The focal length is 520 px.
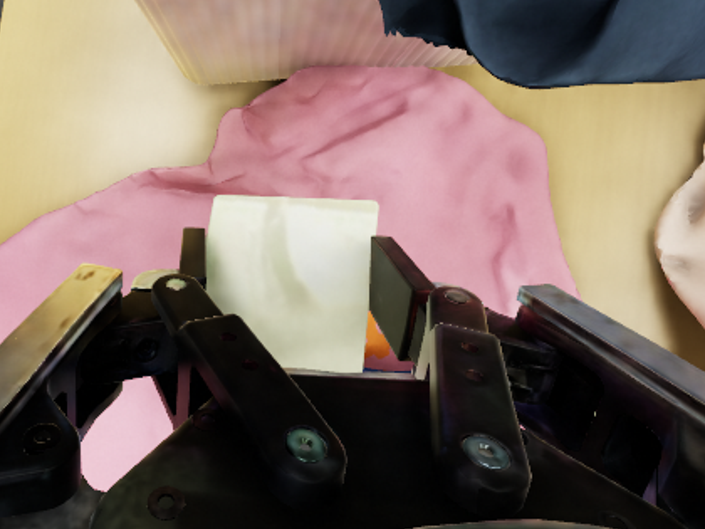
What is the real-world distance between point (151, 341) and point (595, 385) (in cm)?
9.8

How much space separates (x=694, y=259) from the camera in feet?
0.987

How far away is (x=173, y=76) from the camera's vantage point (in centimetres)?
26.8

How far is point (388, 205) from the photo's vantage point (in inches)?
11.03

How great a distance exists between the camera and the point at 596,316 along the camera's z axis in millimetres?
135

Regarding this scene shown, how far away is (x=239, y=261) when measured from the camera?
0.168 m

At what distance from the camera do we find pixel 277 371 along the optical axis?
0.091 m

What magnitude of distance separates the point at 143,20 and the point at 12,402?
0.259 meters

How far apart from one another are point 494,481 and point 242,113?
8.71 inches

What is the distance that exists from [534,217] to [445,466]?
0.232m

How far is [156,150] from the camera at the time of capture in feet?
0.881

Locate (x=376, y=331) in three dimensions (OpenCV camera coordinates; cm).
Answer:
(0.4, 3.2, 29.1)

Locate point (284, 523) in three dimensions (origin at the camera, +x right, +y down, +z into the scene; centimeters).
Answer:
(-1.1, 3.4, 7.4)

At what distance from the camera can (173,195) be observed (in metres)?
0.267

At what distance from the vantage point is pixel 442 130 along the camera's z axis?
287 millimetres

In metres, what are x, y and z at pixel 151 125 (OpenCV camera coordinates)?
(-0.115, -0.079, 0.267)
